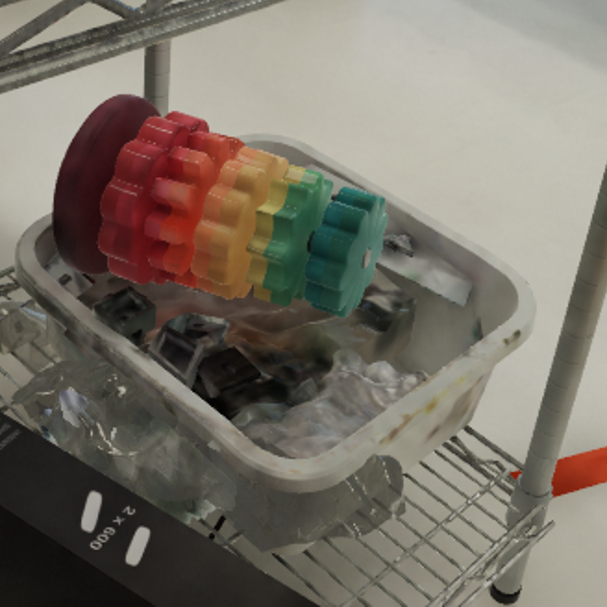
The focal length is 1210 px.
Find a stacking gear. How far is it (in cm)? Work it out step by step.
Location: (359, 232)
Edge pixels: (324, 312), (365, 190)
Apparent span = √((365 − 324)² + (312 − 190)²) = 129 px
Actual span ≈ 10.1 cm
Depth = focal length × actual span / apparent span = 1210 × 10.1 / 129 = 94.7 cm
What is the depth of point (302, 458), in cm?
83.8
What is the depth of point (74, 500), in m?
0.798
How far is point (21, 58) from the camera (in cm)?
38.2
